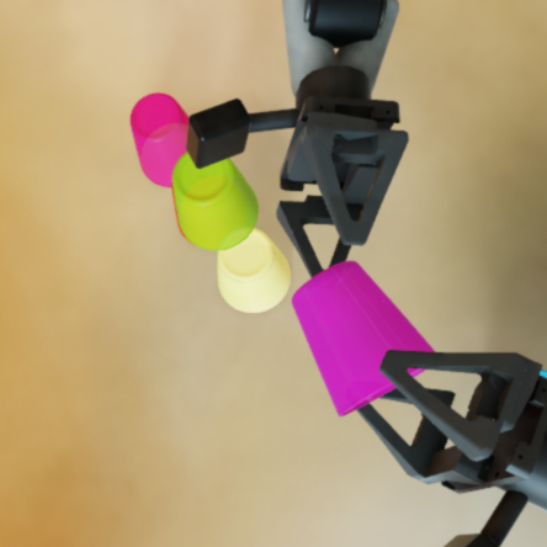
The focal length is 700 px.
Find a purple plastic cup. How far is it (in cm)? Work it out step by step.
Pixel: (343, 354)
Endpoints: (316, 364), (391, 300)
Span in the image = sqrt((391 - 316)^2 + (364 - 300)^2) = 99 px
True span: about 6.4 cm
Distance from the camera = focal length * true span / span in the image = 700 * 6.4 / 99 = 45.3 cm
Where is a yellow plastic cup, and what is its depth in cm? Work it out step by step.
Pixel: (247, 290)
Endpoints: (221, 293), (283, 255)
Span in the image = sqrt((283 - 221)^2 + (293 - 255)^2) = 73 px
True span: about 7.5 cm
Distance from the camera = focal length * true span / span in the image = 700 * 7.5 / 73 = 71.9 cm
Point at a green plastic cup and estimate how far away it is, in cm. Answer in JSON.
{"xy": [217, 211], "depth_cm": 58.5}
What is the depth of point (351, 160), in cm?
46.5
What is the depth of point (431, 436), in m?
0.501
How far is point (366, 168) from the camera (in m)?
0.501
